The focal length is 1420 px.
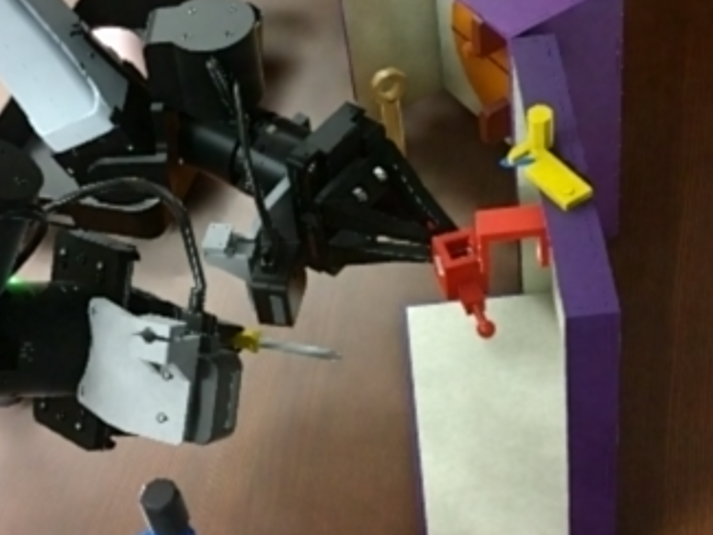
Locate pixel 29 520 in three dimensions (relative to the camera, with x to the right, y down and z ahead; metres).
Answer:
(-0.223, 0.172, 0.973)

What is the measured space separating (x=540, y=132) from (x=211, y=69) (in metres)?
0.209

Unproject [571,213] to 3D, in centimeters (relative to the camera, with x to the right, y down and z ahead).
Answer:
(11.5, -2.9, 76.3)

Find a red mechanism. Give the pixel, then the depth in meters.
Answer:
[461,251], 0.845 meters

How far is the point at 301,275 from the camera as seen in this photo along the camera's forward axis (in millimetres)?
873

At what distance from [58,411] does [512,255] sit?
45.7cm

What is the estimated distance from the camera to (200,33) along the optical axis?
2.838 ft

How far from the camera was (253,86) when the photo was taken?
89.1cm

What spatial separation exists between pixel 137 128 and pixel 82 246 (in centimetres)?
22.6

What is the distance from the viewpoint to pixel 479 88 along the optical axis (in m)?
1.118

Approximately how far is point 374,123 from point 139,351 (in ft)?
0.970

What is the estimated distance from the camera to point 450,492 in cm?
93.6

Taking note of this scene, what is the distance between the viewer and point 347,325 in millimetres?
1056

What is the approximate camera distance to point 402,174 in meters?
0.879

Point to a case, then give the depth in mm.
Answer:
[556, 382], 985 mm

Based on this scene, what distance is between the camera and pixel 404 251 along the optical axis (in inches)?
34.33
